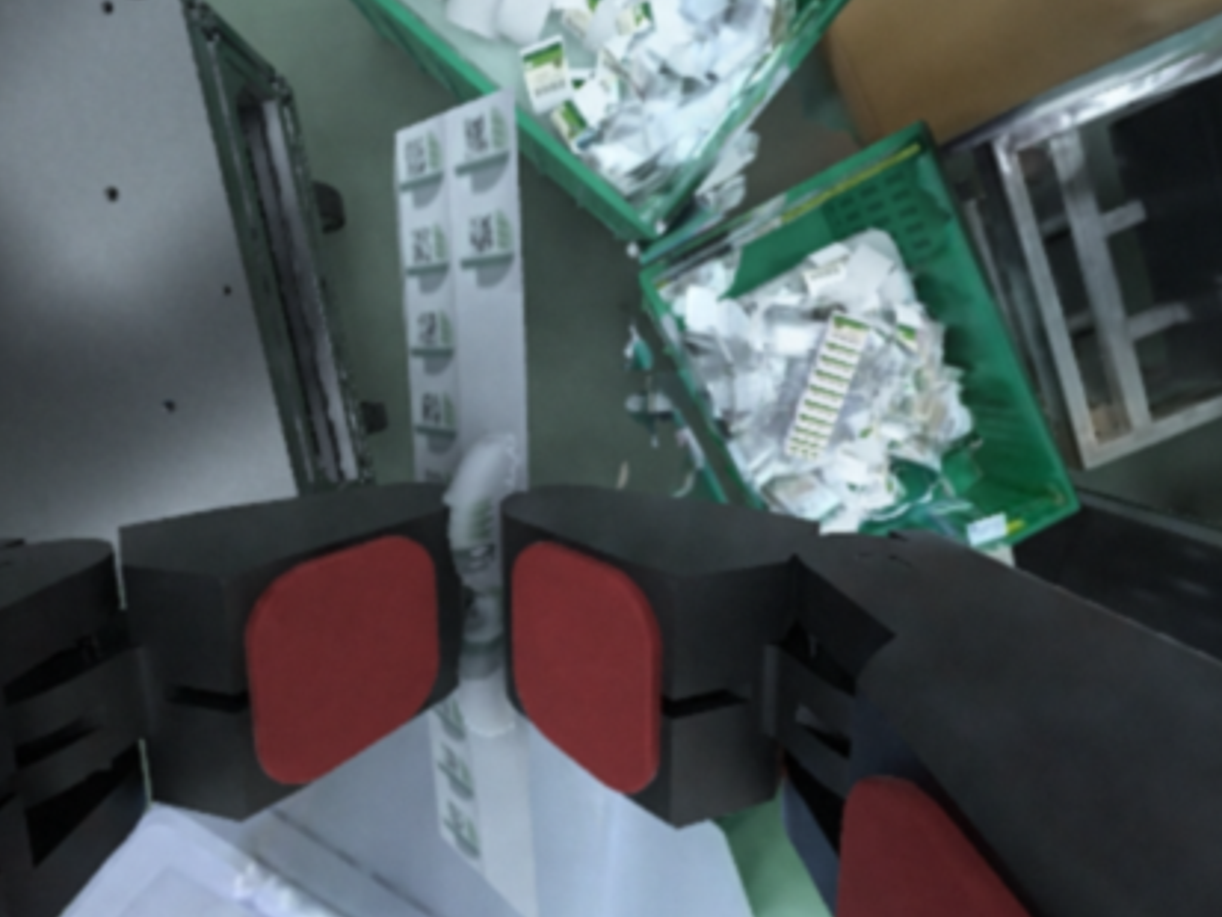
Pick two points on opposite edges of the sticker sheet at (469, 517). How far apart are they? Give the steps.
Actual span ≈ 19.0 cm
Edges: (453, 109), (484, 877)
Apparent span = √((484 − 453)² + (877 − 109)²) = 769 px
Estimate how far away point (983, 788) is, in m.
0.033
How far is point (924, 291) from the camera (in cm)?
72.3
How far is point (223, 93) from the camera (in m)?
0.453
